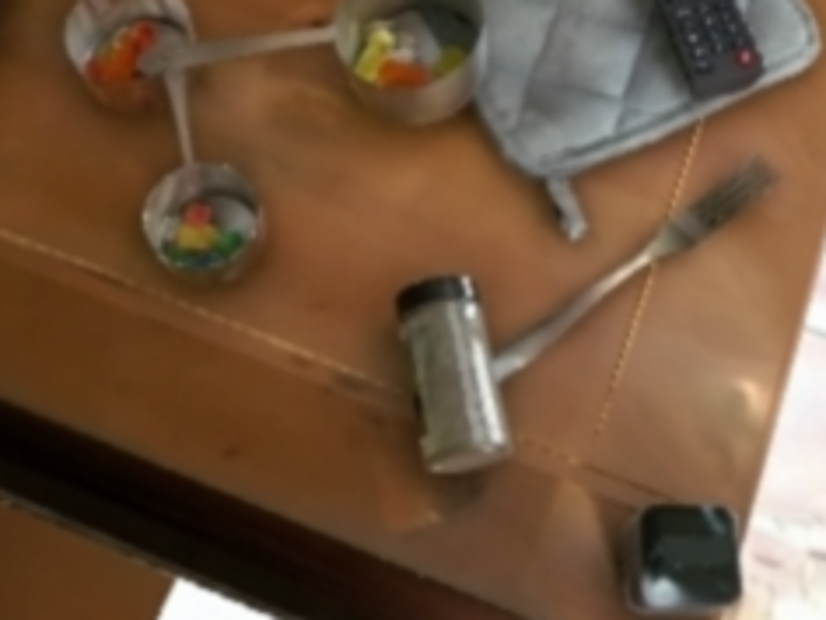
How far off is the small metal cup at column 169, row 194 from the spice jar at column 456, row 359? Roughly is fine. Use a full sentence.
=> The small metal cup at column 169, row 194 lies at a distance from the spice jar at column 456, row 359 of about 0.19 m.
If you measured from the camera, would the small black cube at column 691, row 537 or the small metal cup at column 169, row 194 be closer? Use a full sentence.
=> Between the small black cube at column 691, row 537 and the small metal cup at column 169, row 194, the one that comes first in depth is the small black cube.
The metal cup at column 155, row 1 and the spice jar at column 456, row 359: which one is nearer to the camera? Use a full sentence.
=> Of the metal cup at column 155, row 1 and the spice jar at column 456, row 359, the one in front from the camera's view is the spice jar.
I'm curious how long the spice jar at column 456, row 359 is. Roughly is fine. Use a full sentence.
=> The actual length of the spice jar at column 456, row 359 is close to 0.08 m.
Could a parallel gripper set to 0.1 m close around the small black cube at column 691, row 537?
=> yes
